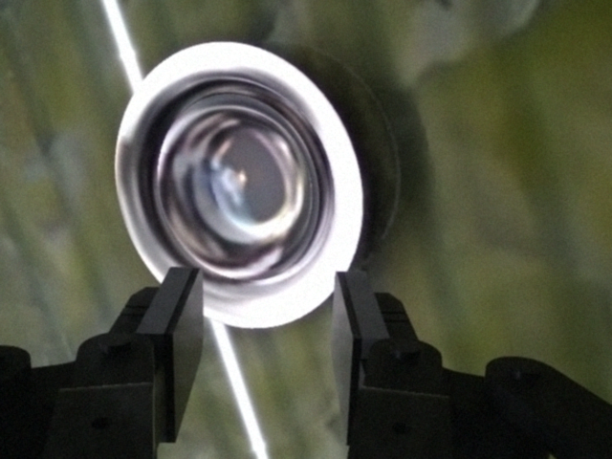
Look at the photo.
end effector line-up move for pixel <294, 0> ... 0.7 cm right; 7.0 cm up
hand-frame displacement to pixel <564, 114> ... 8.8 cm right; 3.6 cm up; 6.5 cm forward
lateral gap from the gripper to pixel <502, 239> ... 7.5 cm right
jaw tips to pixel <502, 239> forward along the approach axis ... 7.2 cm
